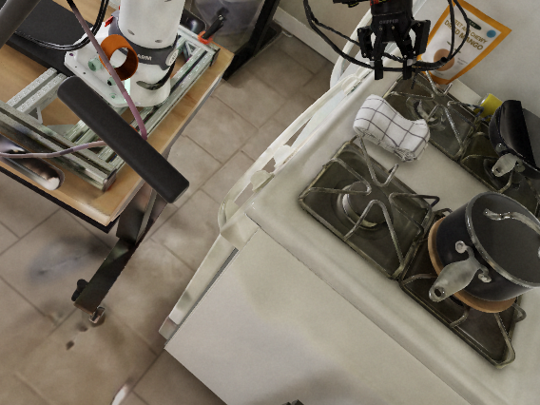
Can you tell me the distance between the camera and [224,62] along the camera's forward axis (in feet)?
3.740

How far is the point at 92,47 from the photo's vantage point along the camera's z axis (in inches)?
32.94

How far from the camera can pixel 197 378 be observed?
1.411 m

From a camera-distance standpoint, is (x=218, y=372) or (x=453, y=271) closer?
(x=453, y=271)

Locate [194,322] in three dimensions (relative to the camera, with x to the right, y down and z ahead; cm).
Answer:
(-19.9, 31.6, 112.8)

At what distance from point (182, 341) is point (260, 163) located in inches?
25.14

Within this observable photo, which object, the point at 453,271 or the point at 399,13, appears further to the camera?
the point at 399,13

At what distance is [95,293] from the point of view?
1296 millimetres

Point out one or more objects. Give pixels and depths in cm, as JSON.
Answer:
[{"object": "white checked tea towel", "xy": [371, 119], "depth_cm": 90.1}, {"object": "saucepan lid", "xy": [515, 254], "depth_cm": 68.4}, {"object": "black flat semicircle", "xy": [509, 129], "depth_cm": 102.7}, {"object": "grate", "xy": [323, 169], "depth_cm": 81.6}, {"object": "oven door", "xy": [231, 208], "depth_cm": 85.2}, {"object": "black saucepan", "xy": [468, 266], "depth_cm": 61.6}]

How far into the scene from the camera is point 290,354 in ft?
3.086

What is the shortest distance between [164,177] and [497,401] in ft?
2.091

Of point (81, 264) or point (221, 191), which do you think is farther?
point (221, 191)

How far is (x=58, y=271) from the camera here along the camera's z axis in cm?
141.0

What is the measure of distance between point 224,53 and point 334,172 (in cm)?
51.7

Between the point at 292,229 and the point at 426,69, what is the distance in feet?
1.317

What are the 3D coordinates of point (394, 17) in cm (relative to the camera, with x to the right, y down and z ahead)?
(22.7, -34.0, 81.1)

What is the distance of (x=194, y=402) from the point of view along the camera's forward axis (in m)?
1.371

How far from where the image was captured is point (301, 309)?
809 millimetres
